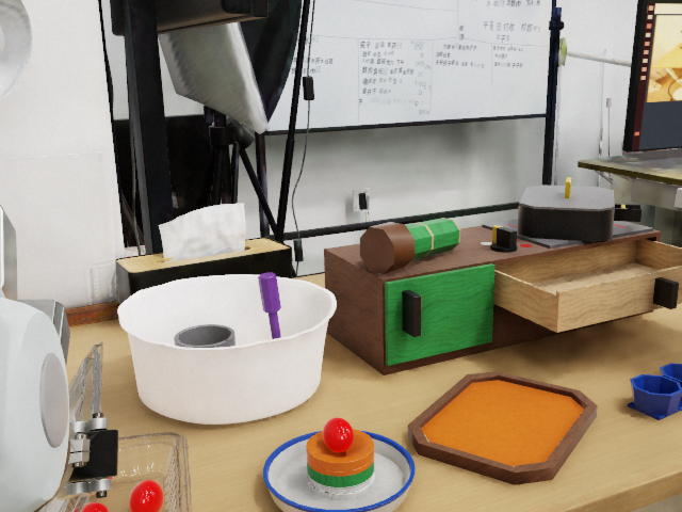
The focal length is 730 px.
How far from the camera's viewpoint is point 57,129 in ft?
3.187

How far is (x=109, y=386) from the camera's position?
2.652 feet

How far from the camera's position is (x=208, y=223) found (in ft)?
3.432

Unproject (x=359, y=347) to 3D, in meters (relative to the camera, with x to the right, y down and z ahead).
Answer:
(0.022, 0.107, 0.864)

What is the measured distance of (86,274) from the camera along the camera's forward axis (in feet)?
3.251

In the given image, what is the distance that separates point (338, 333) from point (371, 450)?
32.6 centimetres

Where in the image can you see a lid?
(590, 196)

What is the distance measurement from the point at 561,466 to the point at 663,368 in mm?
205

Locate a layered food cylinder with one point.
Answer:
(341, 475)

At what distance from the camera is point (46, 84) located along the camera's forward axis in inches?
37.52

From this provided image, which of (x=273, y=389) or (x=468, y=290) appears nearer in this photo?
(x=273, y=389)

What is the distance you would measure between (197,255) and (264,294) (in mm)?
302

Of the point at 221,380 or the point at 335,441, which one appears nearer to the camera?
the point at 335,441

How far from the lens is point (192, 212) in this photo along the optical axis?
3.444 ft

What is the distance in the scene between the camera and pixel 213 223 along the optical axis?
41.34 inches

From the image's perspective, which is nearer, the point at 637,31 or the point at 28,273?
the point at 28,273

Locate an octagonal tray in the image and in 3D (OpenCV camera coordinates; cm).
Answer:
(510, 445), at (15.2, 16.9, 65.5)

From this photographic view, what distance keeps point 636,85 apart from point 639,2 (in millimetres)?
221

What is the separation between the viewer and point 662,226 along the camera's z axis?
2259mm

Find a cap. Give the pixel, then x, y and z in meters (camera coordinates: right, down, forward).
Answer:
(375, 251), at (0.038, -0.005, 0.807)

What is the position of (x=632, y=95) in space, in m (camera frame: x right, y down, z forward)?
(0.807, -0.444, 2.033)
